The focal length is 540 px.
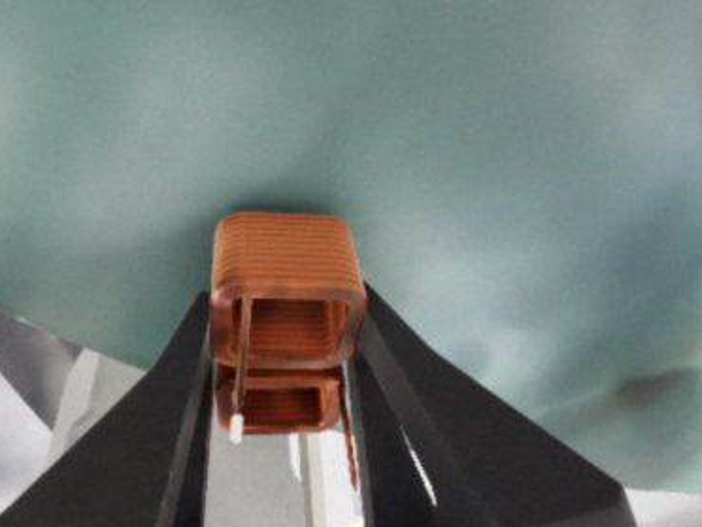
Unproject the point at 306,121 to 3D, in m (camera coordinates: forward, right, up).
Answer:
(0.104, -0.008, 0.028)

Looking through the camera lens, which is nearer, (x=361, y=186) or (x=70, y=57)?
(x=70, y=57)

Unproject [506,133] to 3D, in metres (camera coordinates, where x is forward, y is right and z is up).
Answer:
(0.113, 0.035, 0.027)

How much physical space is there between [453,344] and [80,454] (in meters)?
0.12

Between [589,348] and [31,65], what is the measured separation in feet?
0.60

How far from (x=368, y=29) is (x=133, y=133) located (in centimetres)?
5.0

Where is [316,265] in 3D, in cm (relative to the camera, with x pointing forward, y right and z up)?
(10.3, -0.7, 0.0)

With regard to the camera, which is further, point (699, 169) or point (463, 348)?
point (463, 348)

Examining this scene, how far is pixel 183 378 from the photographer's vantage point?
8.2cm

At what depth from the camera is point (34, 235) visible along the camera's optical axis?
111mm

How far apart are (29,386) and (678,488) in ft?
2.37

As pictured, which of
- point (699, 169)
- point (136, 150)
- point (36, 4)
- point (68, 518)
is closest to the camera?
point (68, 518)

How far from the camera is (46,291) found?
12.4 cm

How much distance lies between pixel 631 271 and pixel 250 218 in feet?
0.38

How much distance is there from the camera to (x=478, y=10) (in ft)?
0.31

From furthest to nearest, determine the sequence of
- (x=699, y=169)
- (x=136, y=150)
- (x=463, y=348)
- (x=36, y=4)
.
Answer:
1. (x=463, y=348)
2. (x=699, y=169)
3. (x=136, y=150)
4. (x=36, y=4)

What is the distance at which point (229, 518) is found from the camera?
337 mm

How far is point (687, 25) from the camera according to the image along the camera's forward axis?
10.1cm

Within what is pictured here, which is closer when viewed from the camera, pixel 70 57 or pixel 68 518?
pixel 68 518

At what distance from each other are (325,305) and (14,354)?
2.121 ft

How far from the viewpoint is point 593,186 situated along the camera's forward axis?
128 millimetres

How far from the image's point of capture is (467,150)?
114 mm

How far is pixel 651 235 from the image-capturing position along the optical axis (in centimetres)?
14.5
